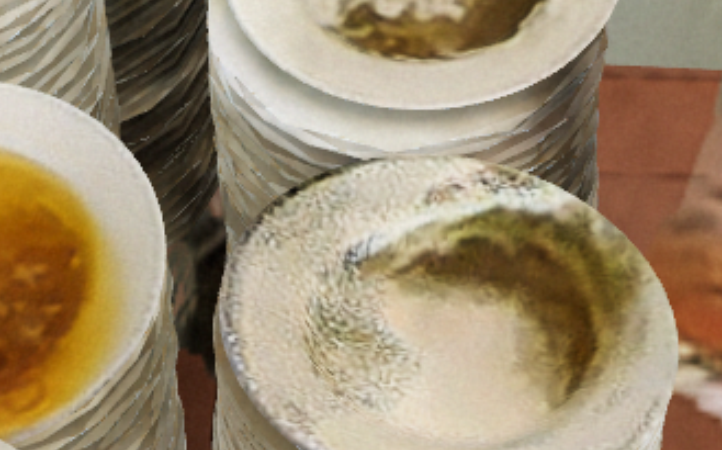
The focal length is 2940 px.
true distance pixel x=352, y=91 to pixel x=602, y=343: 20 cm
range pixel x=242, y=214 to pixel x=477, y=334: 24 cm
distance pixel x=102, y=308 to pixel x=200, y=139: 66 cm
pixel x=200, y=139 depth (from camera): 216 cm
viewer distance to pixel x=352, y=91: 161 cm
